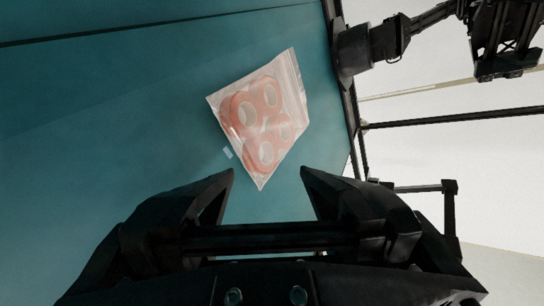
(1) depth of the clear zip bag at (265, 129)
Measure in cm.
Solution: 25.2 centimeters
(2) Need depth of the spot at (319, 199) from the camera. Measure in cm.
Solution: 13.8 centimeters
(3) Tell me if the spot at (359, 256) is farther away than the spot at (210, 207).
Solution: No
(4) what depth is the spot at (147, 40) at
Measure in cm.
Solution: 15.7 centimeters
(5) Need depth of the spot at (76, 187) from the camera. Measure in cm.
Solution: 12.2 centimeters
(6) Which is further off, the spot at (176, 263) or the spot at (100, 134)?
Solution: The spot at (100, 134)
(7) How far apart, point to point, are the spot at (100, 134) and the clear zip bag at (265, 129)? Measure in cm.
Solution: 16.8 centimeters
